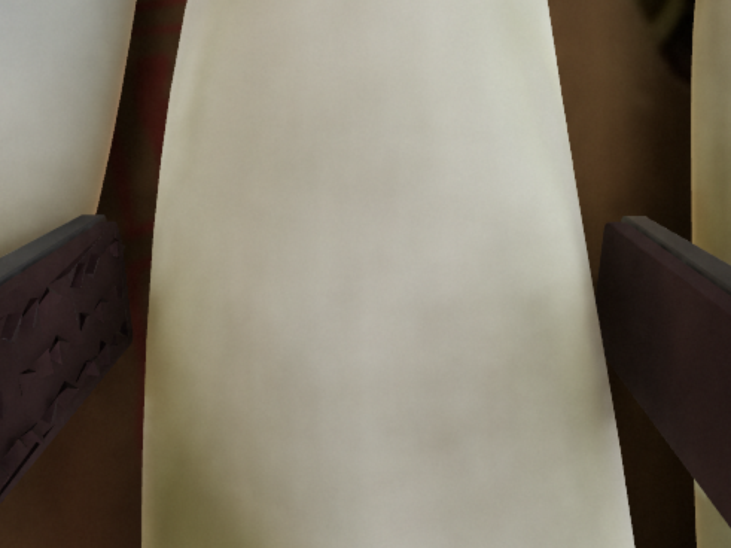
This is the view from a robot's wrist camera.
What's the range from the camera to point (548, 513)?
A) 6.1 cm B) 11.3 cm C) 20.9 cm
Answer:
A) 6.1 cm
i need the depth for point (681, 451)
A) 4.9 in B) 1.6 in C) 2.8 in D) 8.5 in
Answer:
C) 2.8 in
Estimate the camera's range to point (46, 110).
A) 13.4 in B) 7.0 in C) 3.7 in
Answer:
C) 3.7 in
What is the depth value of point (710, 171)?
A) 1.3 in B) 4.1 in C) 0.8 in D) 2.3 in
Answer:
B) 4.1 in
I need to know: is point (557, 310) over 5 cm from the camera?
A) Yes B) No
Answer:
A) Yes
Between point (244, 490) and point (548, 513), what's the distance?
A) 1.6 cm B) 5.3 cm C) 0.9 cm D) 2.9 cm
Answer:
D) 2.9 cm
